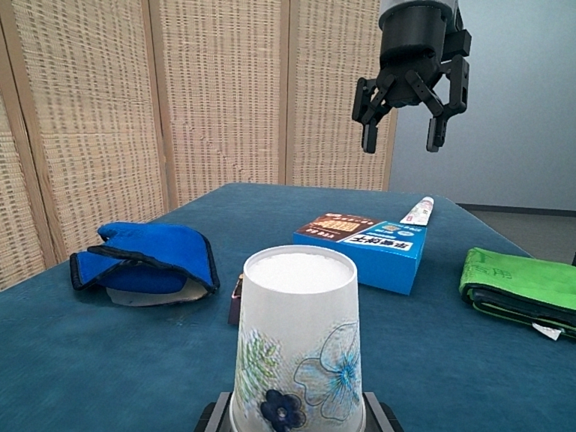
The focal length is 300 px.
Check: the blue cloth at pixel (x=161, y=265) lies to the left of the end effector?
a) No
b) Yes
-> b
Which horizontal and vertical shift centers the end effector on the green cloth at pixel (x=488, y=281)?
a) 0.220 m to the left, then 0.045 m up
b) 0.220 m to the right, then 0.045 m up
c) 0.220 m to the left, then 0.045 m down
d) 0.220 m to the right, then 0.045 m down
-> b
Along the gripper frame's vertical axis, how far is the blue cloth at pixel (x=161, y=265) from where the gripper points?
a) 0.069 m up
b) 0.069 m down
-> a
